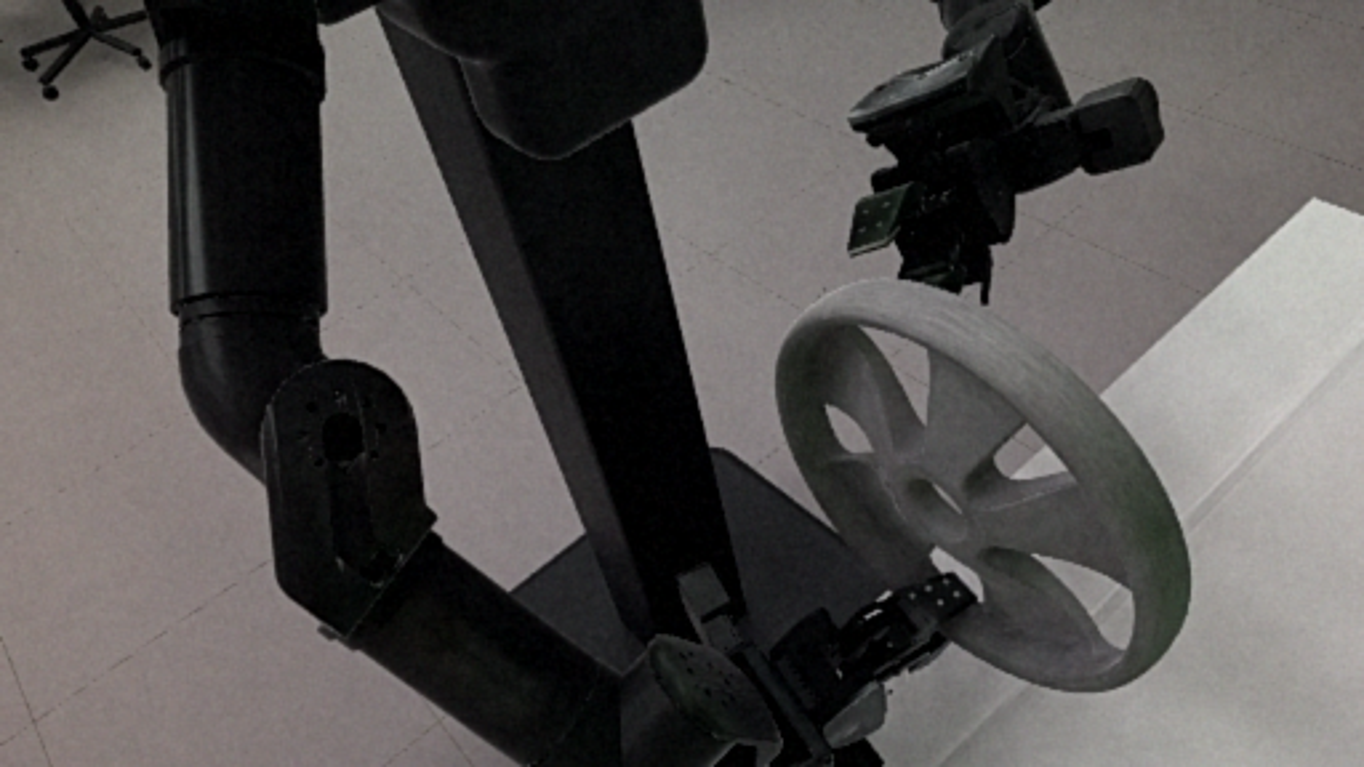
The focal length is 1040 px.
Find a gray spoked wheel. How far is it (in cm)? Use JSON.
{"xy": [995, 382], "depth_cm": 52.9}
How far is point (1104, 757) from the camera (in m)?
0.83
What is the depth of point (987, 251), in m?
0.71
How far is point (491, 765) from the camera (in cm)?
182.7
